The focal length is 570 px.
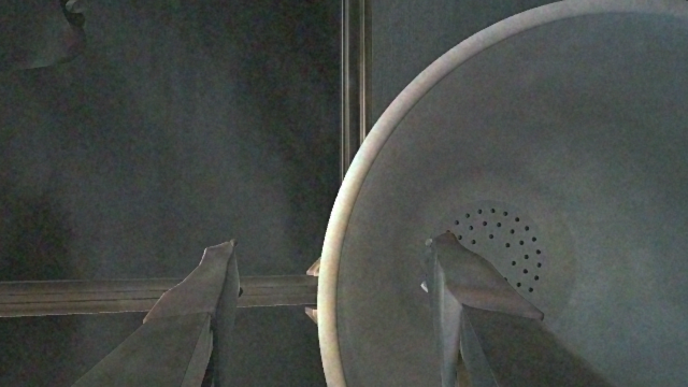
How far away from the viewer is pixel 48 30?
3.9 cm

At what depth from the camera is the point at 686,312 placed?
0.583 ft

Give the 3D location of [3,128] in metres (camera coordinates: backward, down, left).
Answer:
(-0.384, -0.044, 0.229)

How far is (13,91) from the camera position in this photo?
385mm

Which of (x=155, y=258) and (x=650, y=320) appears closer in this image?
(x=650, y=320)

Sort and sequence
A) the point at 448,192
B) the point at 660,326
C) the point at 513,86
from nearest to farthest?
the point at 513,86 → the point at 660,326 → the point at 448,192

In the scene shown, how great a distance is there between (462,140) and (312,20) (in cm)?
29.1

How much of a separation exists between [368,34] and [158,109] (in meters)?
0.167

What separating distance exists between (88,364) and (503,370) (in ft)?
1.317

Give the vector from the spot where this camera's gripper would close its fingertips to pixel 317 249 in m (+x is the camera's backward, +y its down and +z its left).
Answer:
(-0.314, 0.032, 0.018)

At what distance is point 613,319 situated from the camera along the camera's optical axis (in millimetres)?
202

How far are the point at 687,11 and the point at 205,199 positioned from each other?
35.8 cm

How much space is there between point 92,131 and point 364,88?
0.200 m

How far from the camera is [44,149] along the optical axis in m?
0.396

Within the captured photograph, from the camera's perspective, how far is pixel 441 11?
1.115 feet

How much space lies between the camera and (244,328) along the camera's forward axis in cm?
42.9

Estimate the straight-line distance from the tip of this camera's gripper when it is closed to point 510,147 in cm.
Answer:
10.4

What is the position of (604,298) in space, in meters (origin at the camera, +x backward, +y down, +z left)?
(-0.208, 0.038, -0.095)

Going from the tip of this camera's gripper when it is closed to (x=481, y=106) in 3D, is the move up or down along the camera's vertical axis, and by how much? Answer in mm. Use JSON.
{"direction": "up", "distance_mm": 39}

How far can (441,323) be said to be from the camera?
4.47 inches

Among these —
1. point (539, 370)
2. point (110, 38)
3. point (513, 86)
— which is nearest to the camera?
point (539, 370)

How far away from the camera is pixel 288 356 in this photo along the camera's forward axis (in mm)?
431

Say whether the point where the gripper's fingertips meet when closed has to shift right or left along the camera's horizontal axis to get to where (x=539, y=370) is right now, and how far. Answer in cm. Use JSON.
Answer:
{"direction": "right", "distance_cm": 3.1}

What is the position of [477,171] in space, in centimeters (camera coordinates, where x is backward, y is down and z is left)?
(-21.9, -0.8, -5.1)

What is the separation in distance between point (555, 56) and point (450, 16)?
0.202 metres

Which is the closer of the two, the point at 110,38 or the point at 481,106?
the point at 481,106

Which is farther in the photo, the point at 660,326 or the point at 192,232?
the point at 192,232
